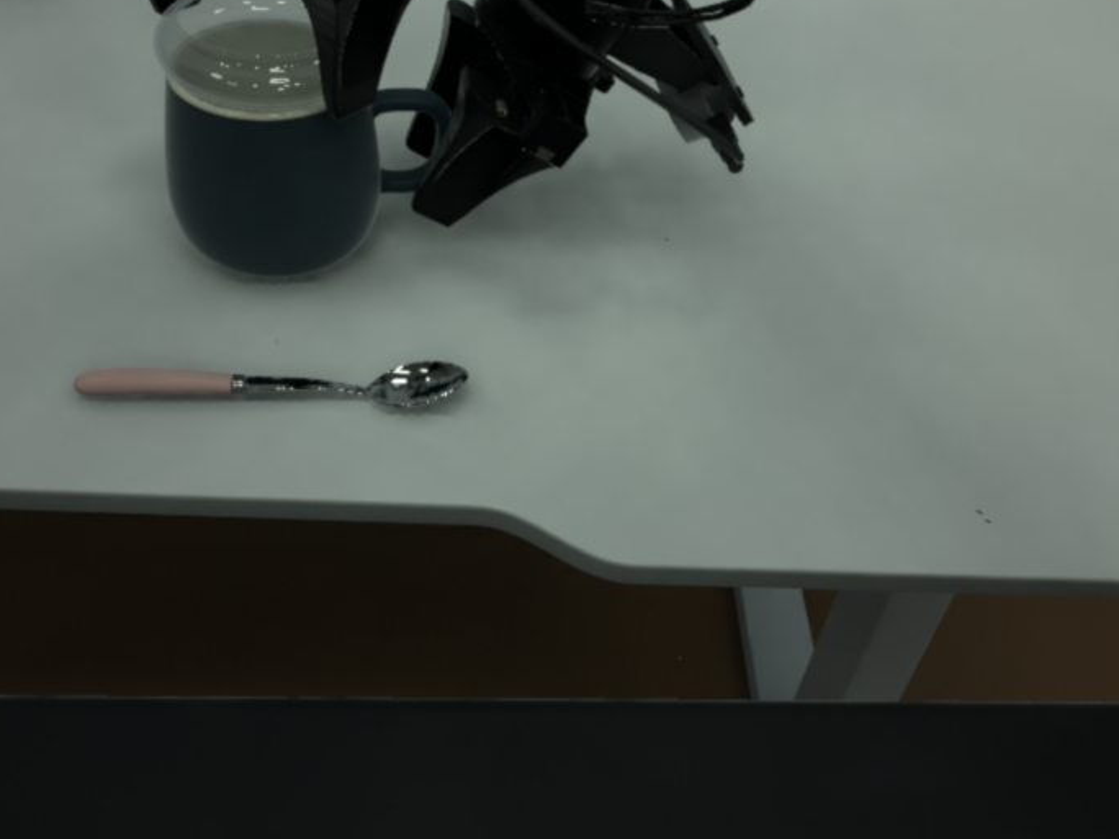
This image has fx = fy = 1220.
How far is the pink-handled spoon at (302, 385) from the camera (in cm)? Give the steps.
Real size ≈ 15.1 cm
Endpoints: (75, 390), (464, 383)
Apparent size = sqrt((464 - 75)^2 + (390 - 383)^2) = 389 px
Depth = focal length * real size / apparent size = 1220 * 15.1 / 389 = 47.4 cm
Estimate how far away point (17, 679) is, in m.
1.210
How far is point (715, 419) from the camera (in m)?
0.509
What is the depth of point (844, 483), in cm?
49.0
